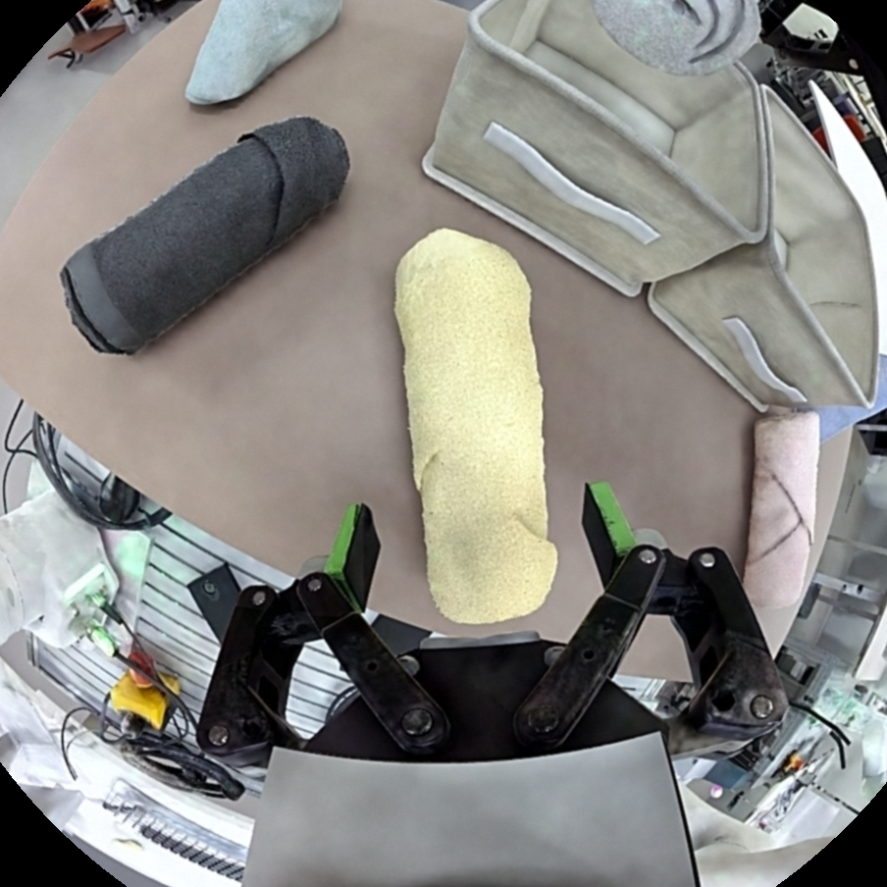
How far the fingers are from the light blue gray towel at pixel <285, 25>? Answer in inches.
16.4
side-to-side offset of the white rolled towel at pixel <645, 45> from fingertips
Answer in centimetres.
right 7.8
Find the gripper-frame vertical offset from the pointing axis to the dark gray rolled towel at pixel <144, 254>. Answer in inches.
up 4.5
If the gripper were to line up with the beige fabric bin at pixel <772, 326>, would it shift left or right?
right
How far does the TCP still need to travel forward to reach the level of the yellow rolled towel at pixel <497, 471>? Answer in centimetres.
3.6
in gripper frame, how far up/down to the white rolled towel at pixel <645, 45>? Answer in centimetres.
up 21.1
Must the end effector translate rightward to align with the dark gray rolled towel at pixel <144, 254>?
No.
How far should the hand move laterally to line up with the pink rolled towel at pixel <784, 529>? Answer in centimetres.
right 33.5
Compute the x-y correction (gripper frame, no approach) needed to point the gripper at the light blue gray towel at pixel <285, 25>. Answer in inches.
left 6.4; up 13.0
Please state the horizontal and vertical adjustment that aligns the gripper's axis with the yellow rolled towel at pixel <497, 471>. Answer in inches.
right 0.5; down 0.5
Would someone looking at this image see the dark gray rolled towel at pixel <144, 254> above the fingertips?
Yes.
